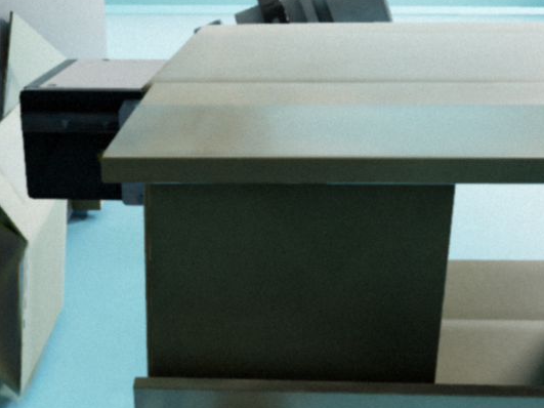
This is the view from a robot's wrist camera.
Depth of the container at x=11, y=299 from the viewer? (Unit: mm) Somewhere near 610 mm.
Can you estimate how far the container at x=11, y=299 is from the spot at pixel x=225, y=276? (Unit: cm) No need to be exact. Just about 54 cm.
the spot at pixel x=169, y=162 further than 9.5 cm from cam no
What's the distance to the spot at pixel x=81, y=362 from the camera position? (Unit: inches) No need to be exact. The depth is 29 in.
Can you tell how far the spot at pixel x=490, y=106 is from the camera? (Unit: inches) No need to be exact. Depth: 4 in.
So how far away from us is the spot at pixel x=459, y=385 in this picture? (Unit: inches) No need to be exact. I'd estimate 5 in.
